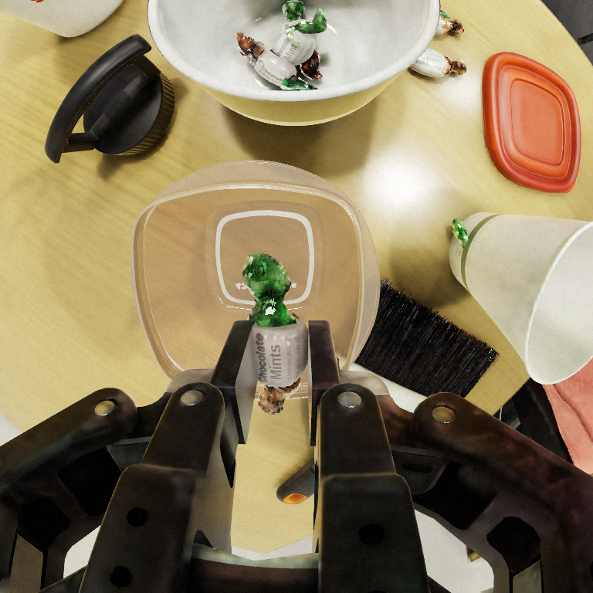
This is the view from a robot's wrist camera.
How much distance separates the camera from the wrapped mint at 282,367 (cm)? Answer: Roughly 9.1 cm.
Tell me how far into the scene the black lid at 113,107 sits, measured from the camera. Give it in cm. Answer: The depth is 13.6 cm.
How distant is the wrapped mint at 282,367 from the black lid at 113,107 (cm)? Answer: Close to 19.3 cm.
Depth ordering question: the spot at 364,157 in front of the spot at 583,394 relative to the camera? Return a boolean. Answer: true
